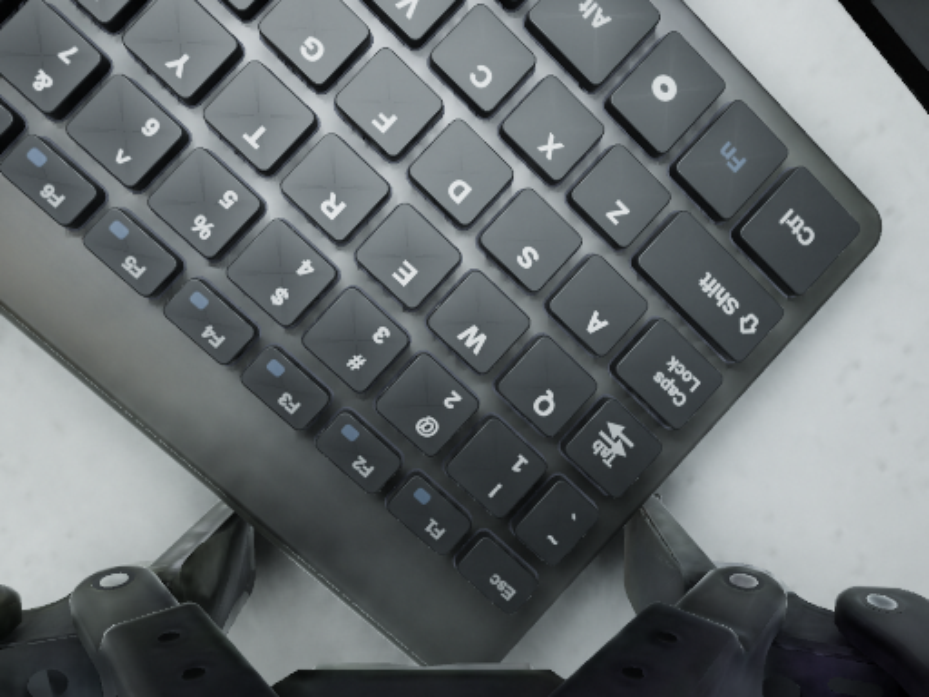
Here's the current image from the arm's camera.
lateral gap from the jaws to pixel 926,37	right 18.6 cm
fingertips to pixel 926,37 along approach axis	11.2 cm
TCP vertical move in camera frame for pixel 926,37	up
